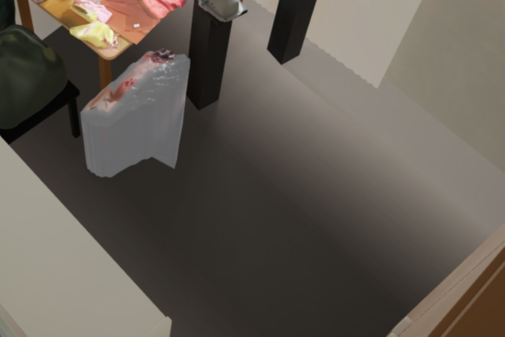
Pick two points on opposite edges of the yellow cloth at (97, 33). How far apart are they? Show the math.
True size ~ 17.0 cm
Endpoints: (79, 26), (112, 39)
Size in pixels = sqrt((112 - 79)**2 + (39 - 26)**2) = 35 px
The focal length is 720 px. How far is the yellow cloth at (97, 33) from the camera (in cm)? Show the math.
Distance from the camera = focal length * true size / size in pixels = 720 * 17.0 / 35 = 349.7 cm
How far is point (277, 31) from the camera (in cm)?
415.8
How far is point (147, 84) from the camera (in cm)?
349.1
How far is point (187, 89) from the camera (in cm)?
408.7
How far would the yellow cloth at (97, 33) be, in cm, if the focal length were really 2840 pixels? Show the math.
Distance from the camera = focal length * true size / size in pixels = 2840 * 17.0 / 35 = 1379.4 cm
